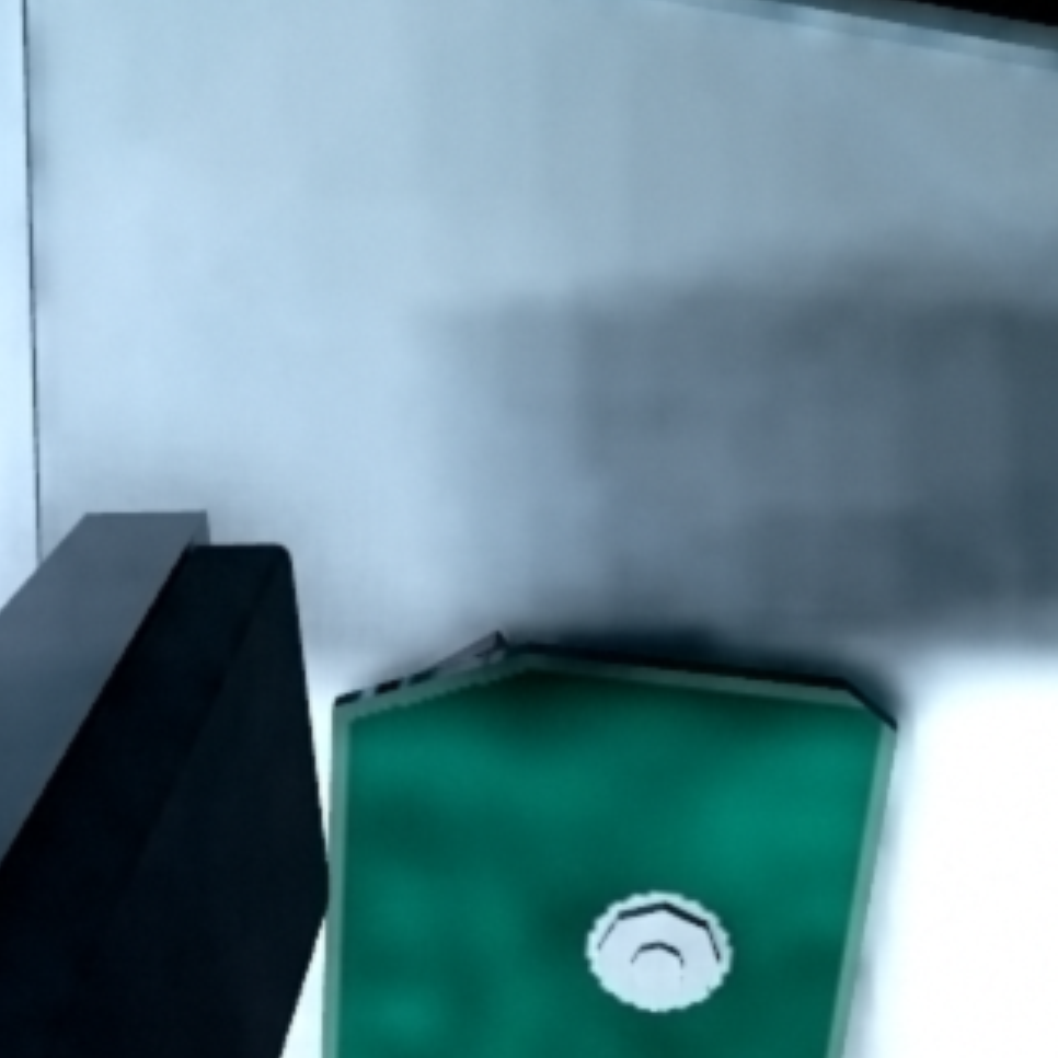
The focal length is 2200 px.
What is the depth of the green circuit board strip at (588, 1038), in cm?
10.1
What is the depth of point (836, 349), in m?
0.088
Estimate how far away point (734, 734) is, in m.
0.094
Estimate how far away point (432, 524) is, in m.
0.092
